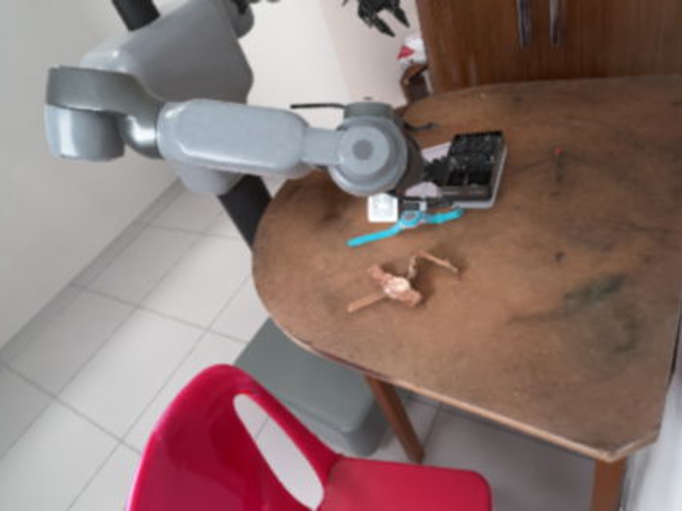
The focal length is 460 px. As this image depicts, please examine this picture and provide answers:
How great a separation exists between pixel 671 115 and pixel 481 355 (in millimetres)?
573

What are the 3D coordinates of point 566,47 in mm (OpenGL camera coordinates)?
(653, 606, -1356)

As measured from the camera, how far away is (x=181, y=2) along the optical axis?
94.4 cm

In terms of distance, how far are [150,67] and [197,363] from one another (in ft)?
5.109

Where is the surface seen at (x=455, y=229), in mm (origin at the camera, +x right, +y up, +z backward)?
(194, 45, -783)

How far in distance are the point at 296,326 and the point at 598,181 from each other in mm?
543

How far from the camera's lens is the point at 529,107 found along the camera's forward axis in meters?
0.964

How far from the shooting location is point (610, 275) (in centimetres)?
62.9

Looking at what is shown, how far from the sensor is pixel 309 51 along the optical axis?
7.488ft

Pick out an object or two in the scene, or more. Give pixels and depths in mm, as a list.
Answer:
- turquoise digital watch [406,217]: 806 mm
- rose gold link watch [393,291]: 697 mm

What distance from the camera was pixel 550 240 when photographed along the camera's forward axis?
703 millimetres

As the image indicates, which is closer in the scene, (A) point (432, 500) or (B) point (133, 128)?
(B) point (133, 128)

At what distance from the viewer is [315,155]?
0.502 meters

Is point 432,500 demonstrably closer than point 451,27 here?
Yes

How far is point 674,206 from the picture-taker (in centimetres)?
67.5

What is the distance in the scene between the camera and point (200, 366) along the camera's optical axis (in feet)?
6.858

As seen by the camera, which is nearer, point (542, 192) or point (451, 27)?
point (542, 192)

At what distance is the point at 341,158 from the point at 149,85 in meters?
0.562
